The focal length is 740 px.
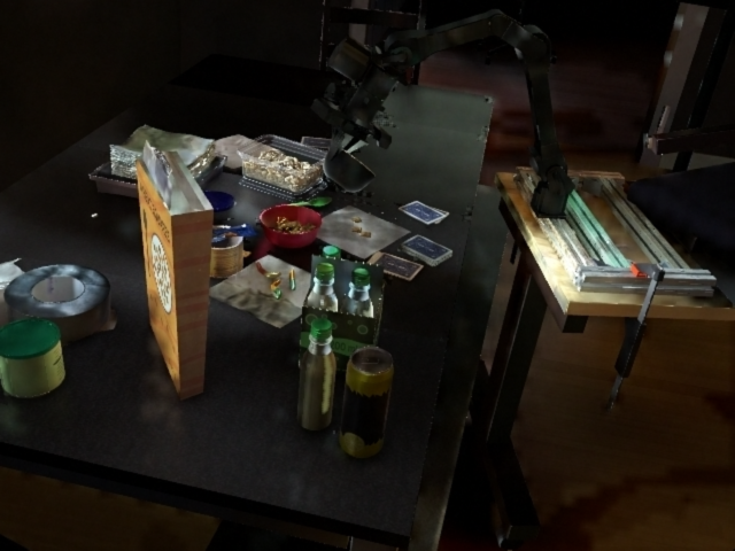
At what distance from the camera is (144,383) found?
1075 mm

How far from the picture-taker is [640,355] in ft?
8.295

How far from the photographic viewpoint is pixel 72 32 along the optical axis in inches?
104.38

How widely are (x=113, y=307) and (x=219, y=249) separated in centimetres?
20.2

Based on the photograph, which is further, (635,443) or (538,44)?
(635,443)

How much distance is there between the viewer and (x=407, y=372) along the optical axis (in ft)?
3.787

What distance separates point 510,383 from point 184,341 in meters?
1.017

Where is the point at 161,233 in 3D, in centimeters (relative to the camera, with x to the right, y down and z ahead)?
(-27.0, -5.5, 97.4)

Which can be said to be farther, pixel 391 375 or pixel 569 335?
pixel 569 335

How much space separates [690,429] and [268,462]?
168.3cm

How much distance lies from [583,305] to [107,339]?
0.852 metres

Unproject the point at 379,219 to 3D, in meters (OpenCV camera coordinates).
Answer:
(0.026, -0.118, 1.577)

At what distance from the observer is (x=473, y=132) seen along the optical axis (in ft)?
6.856

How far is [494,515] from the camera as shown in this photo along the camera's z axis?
6.156ft

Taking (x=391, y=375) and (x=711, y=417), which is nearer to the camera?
(x=391, y=375)

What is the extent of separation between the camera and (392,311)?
4.241 ft

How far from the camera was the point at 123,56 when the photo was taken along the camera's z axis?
3062 mm
